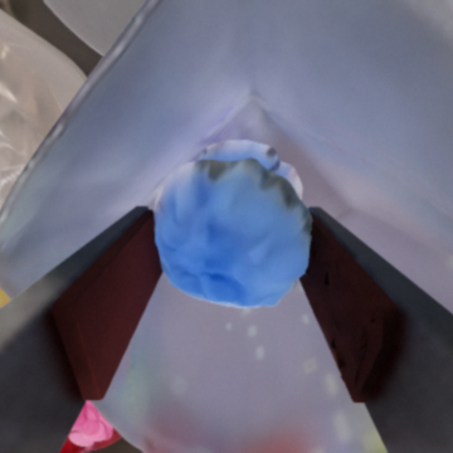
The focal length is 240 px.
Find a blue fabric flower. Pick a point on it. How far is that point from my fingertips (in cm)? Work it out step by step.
Where the fingertips would meet: pixel (228, 241), depth: about 7.7 cm
Blue fabric flower: pixel (203, 235), depth: about 6.5 cm
Forward = object depth - fingertip depth = 6.5 - 7.7 = -1.2 cm
Right of the fingertips: about -0.7 cm
Down from the fingertips: about -0.2 cm
Straight-line distance = sqrt(forward^2 + right^2 + down^2) = sqrt((-1.2)^2 + (-0.7)^2 + (-0.2)^2) = 1.4 cm
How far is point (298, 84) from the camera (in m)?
0.065
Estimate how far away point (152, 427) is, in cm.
6.2
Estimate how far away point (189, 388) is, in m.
0.076
